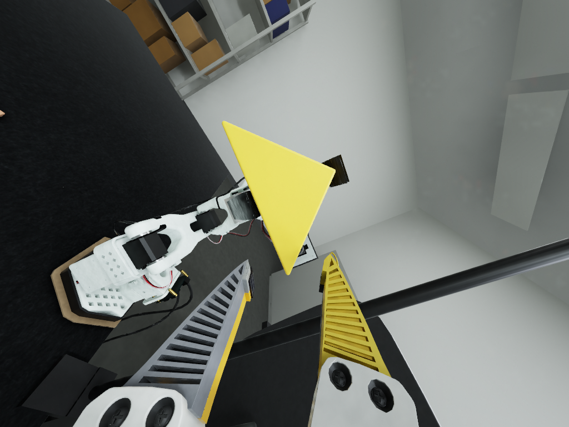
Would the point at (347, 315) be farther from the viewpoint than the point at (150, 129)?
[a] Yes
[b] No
b
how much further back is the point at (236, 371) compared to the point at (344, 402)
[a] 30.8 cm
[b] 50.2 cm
b
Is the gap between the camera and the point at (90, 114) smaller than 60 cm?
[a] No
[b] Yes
b
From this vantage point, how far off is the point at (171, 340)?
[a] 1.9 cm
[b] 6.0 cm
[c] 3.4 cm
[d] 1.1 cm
b
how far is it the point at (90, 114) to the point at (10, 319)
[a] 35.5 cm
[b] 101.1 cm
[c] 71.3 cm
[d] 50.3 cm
a
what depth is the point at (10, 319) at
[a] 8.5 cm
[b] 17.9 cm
b
